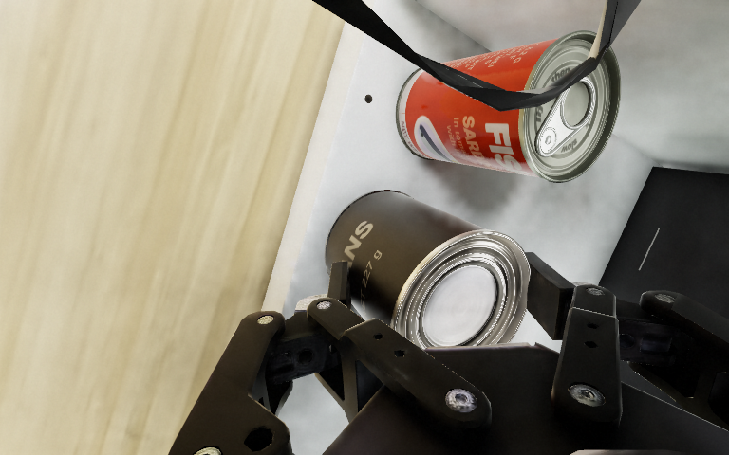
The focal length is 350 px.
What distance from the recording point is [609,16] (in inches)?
3.06

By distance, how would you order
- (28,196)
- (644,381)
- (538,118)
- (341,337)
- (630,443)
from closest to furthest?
(630,443), (341,337), (538,118), (28,196), (644,381)

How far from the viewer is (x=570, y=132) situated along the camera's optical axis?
13.7cm

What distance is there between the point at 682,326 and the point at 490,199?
0.498ft

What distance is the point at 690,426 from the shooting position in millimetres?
70

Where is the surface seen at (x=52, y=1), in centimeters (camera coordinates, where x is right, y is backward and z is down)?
(-13.7, -15.4, -9.9)

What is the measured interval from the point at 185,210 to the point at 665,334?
22.0 cm

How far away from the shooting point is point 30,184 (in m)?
0.17

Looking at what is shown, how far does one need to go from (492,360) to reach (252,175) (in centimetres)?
17.0

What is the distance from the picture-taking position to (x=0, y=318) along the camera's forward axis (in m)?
0.18

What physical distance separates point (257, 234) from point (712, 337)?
0.21m

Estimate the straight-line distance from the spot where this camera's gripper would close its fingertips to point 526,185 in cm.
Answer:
13.2

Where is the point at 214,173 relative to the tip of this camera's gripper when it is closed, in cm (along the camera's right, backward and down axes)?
(-11.7, -3.0, -5.1)

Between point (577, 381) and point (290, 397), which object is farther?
point (290, 397)

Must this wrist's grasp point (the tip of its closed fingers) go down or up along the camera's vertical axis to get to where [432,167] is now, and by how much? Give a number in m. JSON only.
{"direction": "up", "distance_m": 0.057}

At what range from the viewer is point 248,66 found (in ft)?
0.64

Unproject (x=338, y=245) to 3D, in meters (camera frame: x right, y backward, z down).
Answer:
(-0.013, -0.174, 0.009)

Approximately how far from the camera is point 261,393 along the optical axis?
0.09 meters

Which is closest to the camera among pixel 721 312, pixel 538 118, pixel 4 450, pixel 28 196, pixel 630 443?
pixel 630 443

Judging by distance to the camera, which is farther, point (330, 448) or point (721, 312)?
point (721, 312)

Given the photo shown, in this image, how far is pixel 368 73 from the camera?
183 mm

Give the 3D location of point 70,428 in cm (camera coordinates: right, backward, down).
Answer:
(-17.2, -20.5, 11.8)

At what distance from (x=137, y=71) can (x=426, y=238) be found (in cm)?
16.4

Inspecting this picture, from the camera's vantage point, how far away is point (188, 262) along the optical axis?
0.21 metres

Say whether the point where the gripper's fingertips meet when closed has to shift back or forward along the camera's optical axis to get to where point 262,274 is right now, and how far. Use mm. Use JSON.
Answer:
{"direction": "forward", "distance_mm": 59}

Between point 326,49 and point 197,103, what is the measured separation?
0.08 meters

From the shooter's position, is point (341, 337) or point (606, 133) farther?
point (606, 133)
